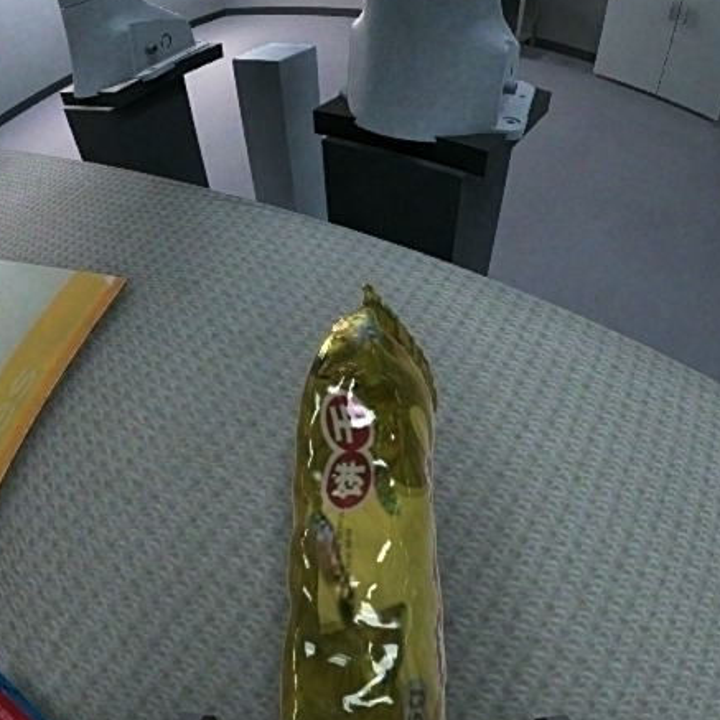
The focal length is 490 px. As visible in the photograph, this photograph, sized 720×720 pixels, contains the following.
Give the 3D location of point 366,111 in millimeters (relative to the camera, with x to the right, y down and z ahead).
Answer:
(4, -214, 386)

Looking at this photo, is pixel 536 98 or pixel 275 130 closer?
pixel 536 98

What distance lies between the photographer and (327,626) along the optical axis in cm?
11.8

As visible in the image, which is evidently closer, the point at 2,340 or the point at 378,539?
the point at 378,539

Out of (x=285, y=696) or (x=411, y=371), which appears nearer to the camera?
(x=285, y=696)

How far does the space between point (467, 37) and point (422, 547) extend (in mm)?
362

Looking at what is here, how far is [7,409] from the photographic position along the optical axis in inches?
9.25

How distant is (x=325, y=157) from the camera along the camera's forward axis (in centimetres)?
43.9

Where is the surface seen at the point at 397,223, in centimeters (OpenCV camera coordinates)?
(3.5, -12.9, 45.0)

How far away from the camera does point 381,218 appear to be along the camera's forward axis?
1.500 ft

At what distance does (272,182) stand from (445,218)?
353mm

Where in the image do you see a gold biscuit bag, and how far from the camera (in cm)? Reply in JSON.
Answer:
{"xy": [335, 653], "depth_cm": 11.5}

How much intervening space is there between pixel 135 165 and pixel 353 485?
68.1cm

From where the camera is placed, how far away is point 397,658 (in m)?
0.11

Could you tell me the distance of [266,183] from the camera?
684 mm

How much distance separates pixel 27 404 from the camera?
0.24 meters

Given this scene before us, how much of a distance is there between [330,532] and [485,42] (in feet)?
1.22

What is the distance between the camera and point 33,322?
276 millimetres
